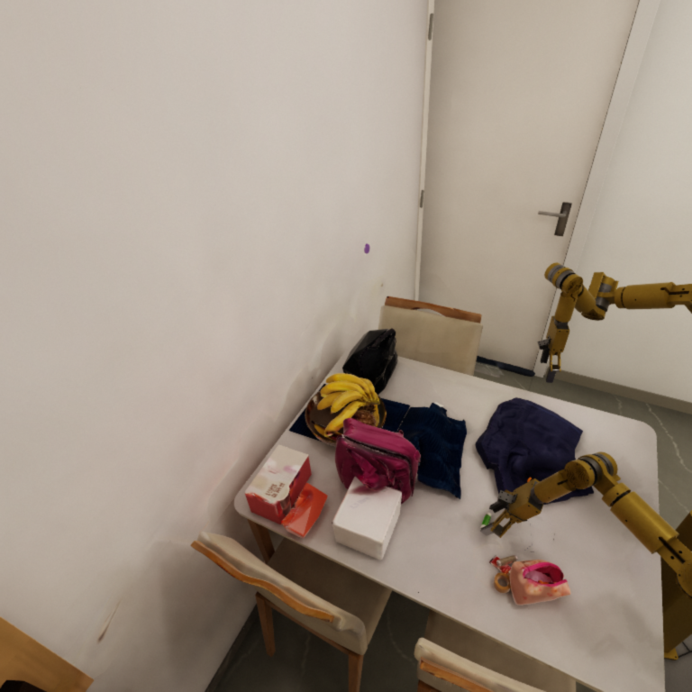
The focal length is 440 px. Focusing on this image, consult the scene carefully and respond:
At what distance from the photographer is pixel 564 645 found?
105.1 centimetres

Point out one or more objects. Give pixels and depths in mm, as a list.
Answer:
- white box (371, 518): 1211 mm
- orange packet (293, 523): 1272 mm
- magenta backpack (374, 467): 1285 mm
- black bag (376, 349): 1682 mm

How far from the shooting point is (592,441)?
1497mm

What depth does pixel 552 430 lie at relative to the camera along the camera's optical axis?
1.49 meters

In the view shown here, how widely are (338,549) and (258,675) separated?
890 millimetres

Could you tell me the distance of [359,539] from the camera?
3.936 ft

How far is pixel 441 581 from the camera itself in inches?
46.42

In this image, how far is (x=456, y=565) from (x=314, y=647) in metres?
0.94

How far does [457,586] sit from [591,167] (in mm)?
1945

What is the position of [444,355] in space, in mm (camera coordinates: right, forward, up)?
(426, 1888, -41)

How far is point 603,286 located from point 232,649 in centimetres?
196.2

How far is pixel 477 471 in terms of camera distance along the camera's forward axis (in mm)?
1434

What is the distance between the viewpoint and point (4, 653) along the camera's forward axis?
821mm

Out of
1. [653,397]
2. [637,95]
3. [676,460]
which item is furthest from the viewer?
[653,397]

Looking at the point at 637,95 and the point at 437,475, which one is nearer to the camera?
the point at 437,475

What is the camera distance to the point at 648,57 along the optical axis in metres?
1.76

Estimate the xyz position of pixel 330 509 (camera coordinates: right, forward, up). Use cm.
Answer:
(-4.9, 136.1, -50.9)
